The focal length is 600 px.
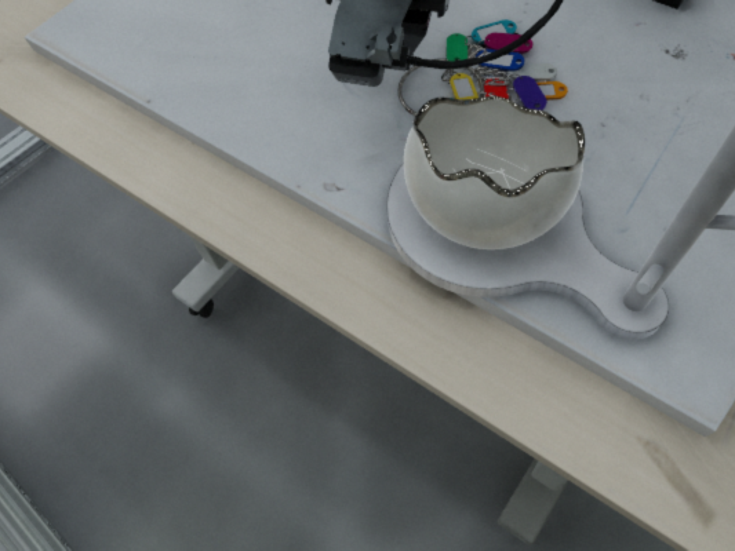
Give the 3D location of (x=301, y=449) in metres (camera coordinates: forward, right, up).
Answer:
(1.075, -0.117, -0.310)

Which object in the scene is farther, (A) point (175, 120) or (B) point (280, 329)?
(B) point (280, 329)

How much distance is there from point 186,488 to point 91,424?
22.9cm

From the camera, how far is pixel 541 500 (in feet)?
3.04

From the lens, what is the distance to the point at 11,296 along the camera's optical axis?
4.185ft

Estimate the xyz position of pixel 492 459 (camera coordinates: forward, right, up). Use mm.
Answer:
(1041, 217, -317)

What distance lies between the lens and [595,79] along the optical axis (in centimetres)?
59.5

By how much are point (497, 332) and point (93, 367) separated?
950 millimetres

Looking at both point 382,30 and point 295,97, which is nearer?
point 382,30

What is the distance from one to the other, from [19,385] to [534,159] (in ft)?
3.61

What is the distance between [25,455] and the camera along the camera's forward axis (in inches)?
43.67

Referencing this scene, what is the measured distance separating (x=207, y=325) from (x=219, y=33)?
671mm

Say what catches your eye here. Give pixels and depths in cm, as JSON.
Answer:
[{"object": "cream bowl", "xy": [466, 171], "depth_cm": 40.5}, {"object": "white peg stand", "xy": [561, 267], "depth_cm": 48.0}]

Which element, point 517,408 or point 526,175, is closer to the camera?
point 517,408

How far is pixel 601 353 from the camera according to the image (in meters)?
0.46

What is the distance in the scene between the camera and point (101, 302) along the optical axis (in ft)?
4.11

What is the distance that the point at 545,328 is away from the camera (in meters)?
0.47

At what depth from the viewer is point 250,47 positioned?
2.143 ft
